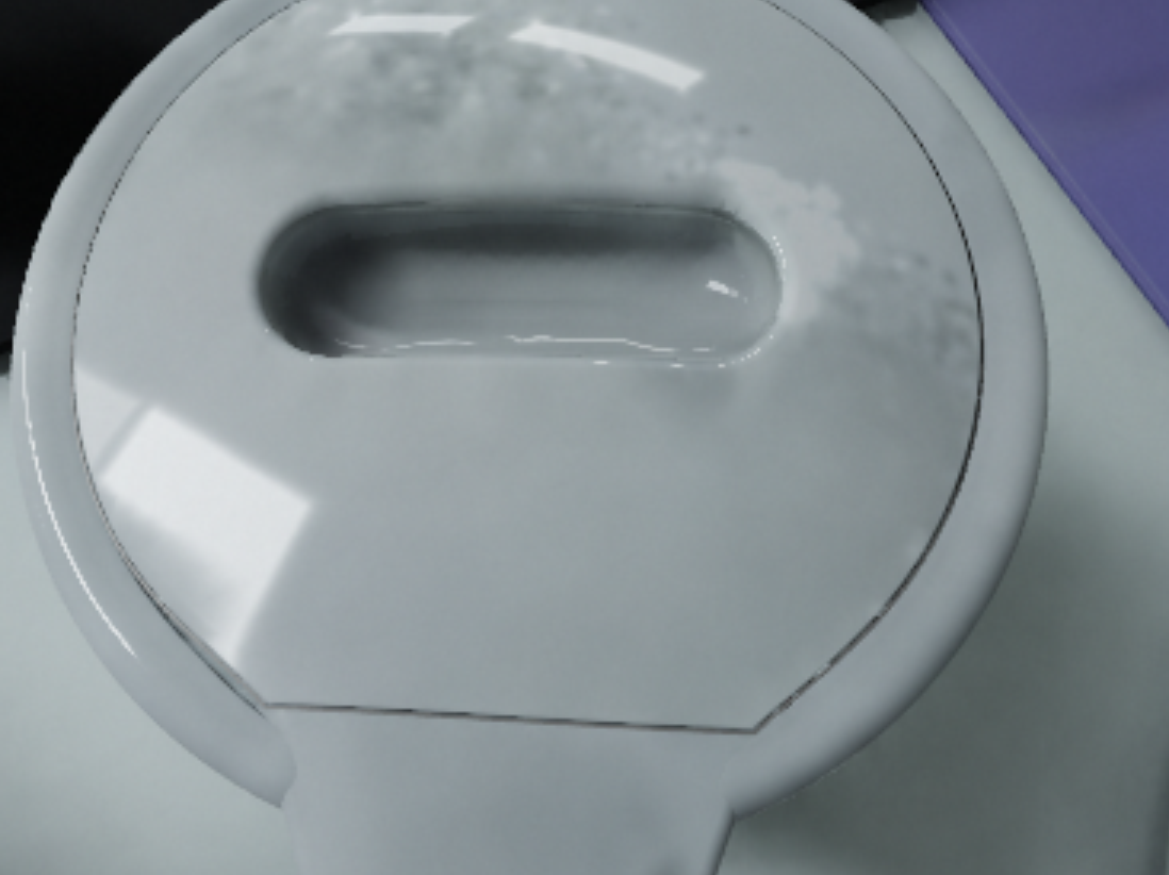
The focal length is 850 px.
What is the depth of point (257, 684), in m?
0.089
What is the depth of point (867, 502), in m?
0.090
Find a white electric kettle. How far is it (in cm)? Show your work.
Location: (675, 538)
Edges: (41, 552), (1011, 552)
Span in pixels = 1011 - 41 = 970 px
Actual span ≈ 10.4 cm
Depth = focal length × actual span / span in pixels = 850 × 10.4 / 970 = 9.1 cm
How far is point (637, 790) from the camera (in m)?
0.085
